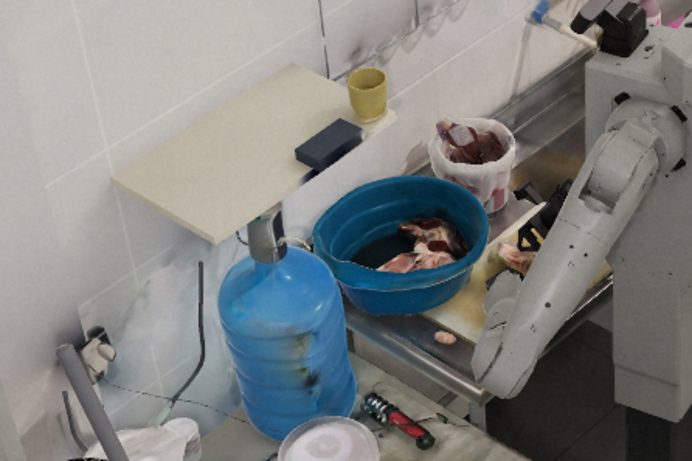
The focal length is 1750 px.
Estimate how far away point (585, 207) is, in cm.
319.7
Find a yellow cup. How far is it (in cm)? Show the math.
Position in the image: (366, 106)
Opposite edges: (364, 68), (372, 117)
Apparent span = √((372 - 364)² + (117 - 68)²) = 50 px
True span ≈ 10.8 cm
Depth = focal length × true span / apparent span = 1750 × 10.8 / 50 = 378.0 cm
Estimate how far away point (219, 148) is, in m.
3.58
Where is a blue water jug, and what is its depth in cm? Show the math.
Position in the image: (284, 322)
Opposite edges: (231, 357), (345, 325)
Apparent span = √((345 - 231)² + (357 - 325)²) = 118 px
True span ≈ 26.0 cm
Depth = focal length × true span / apparent span = 1750 × 26.0 / 118 = 385.6 cm
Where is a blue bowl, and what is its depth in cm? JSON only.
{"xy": [366, 211], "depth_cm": 416.3}
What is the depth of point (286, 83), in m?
3.74
